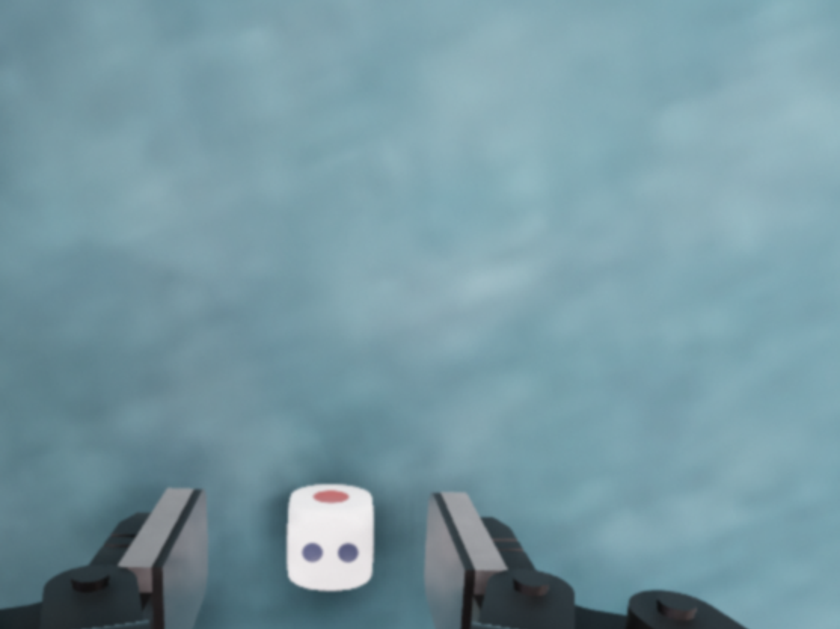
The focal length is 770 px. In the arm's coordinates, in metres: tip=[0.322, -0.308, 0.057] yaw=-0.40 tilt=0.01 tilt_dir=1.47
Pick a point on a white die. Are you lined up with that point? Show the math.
White die: at (332, 561)
Spot straight below the gripper: (317, 536)
Offset right in the picture ≈ 0.004 m
Offset up in the picture ≈ -0.006 m
Picture right, in the arm's axes = (cos(yaw), sin(yaw)) = (cos(-0.40), sin(-0.40)) = (0.921, -0.389)
Picture up, in the arm's axes = (-sin(yaw), cos(yaw)) = (0.389, 0.921)
Move = offset right × picture right + offset up × picture up = 0.004 × (0.921, -0.389) + (-0.006) × (0.389, 0.921) = (0.001, -0.007) m
Target = tip + move = (0.322, -0.308) + (0.001, -0.007) = (0.323, -0.315) m
Length of the move = √(0.001² + (-0.007)²) = 0.007 m
Lined up (within 0.02 m)? 0.007 < 0.02, so yes
